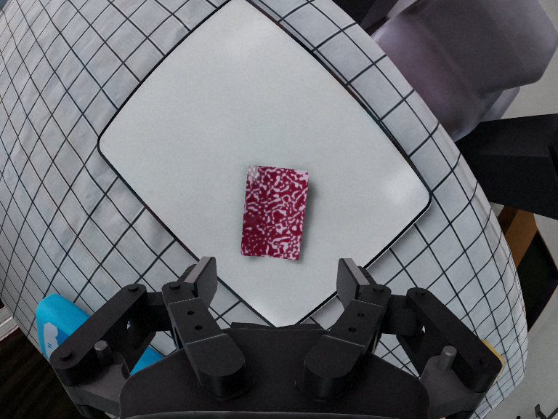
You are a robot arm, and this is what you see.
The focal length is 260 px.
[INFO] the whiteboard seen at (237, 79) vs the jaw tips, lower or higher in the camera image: Higher.
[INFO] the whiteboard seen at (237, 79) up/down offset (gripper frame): 14 centimetres up.
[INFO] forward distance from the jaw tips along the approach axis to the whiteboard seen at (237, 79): 10 centimetres.
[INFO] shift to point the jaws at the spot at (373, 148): 9 centimetres to the right / 8 centimetres up.
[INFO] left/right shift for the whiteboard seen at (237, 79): 4 centimetres to the left.
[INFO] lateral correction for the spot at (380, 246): Right.
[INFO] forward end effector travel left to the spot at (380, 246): 10 centimetres.
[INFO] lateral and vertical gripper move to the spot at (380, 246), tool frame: 11 centimetres to the right / 2 centimetres down.
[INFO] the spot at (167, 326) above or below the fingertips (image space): Below.
